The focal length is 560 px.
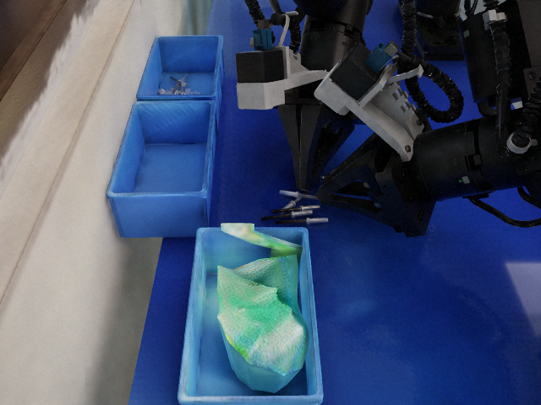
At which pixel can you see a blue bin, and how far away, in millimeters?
[163, 175], 552 millimeters

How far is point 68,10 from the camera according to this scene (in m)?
0.460

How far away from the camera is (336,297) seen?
444mm

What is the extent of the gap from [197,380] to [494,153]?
26.2cm

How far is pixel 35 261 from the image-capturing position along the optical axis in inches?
12.58

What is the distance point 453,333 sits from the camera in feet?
1.378

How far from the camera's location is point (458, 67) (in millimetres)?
731

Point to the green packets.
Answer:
(259, 310)

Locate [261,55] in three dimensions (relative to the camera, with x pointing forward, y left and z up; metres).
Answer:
(0.437, 0.007, 0.115)

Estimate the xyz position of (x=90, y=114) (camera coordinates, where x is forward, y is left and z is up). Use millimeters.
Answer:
(421, 136, 67)

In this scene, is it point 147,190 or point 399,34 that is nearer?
point 147,190

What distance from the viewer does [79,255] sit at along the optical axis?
1.301 ft

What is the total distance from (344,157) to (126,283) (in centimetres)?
25.3

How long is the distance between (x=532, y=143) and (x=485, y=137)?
0.231 ft

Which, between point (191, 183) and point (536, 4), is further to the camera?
point (191, 183)

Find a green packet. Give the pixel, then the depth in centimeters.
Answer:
[238, 232], 40.7 centimeters

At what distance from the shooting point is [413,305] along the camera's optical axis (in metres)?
0.440

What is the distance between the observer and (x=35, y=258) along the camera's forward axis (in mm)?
321

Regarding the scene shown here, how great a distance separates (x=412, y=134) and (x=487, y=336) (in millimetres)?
163
